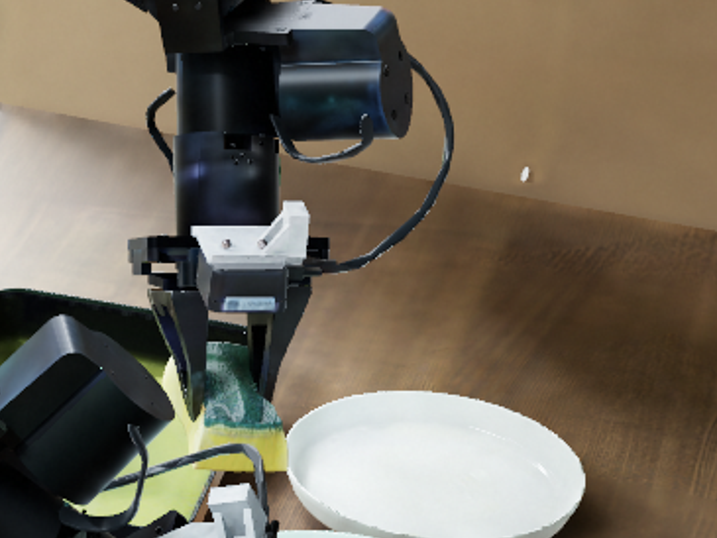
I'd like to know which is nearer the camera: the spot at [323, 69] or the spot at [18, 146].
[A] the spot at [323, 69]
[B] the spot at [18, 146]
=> A
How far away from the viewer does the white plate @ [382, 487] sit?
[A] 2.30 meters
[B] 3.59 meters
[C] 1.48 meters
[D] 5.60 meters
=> A
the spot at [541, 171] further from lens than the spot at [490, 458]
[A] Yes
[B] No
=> A
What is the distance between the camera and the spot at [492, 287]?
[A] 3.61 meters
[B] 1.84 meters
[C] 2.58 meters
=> C
